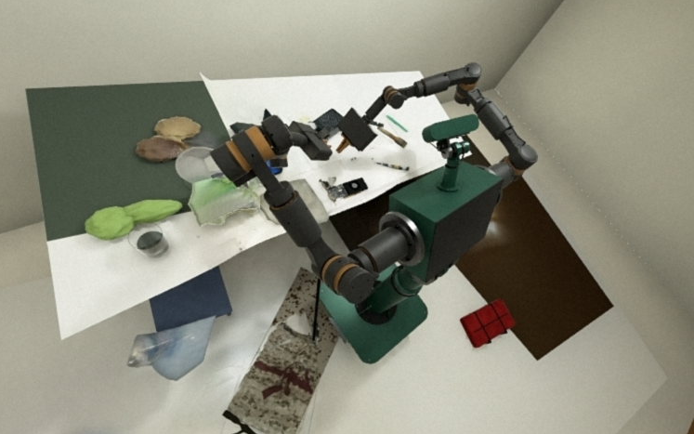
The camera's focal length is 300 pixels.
Q: closest to cam between the wrinkled lumps @ (168,136) and the drinking glass @ (148,243)?
A: the drinking glass
Q: Of the spot at pixel (458,50) and the spot at pixel (151,16), which is a longer way from the camera?
A: the spot at pixel (458,50)
Q: Depth reading at the spot at pixel (180,135)? [cm] Roughly is fine.
A: 117 cm
Q: Which is nearest the camera out of the spot at pixel (307,151) and the spot at pixel (492,262)?
A: the spot at pixel (307,151)
Q: Distance, the wrinkled lumps @ (168,136) to the drinking glass @ (148,243)? [cm] Roughly is fine.
A: 43 cm
